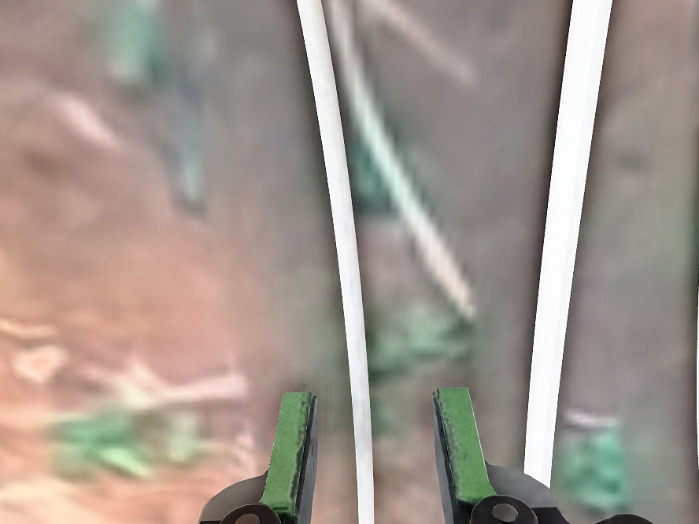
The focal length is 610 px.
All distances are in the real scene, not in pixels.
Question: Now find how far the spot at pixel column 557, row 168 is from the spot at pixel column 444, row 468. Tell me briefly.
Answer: 2.7 in or so.

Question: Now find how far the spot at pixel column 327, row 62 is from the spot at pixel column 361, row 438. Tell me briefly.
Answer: 3.7 in or so.

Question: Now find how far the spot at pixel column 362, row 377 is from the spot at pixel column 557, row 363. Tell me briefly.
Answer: 1.9 in or so.

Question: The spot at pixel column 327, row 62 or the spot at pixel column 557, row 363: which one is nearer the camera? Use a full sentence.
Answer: The spot at pixel column 327, row 62 is closer to the camera.

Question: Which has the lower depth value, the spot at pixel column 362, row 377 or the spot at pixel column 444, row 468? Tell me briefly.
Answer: It's the spot at pixel column 444, row 468.

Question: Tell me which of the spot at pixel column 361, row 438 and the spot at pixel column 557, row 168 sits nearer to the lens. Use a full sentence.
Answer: The closer one is the spot at pixel column 557, row 168.

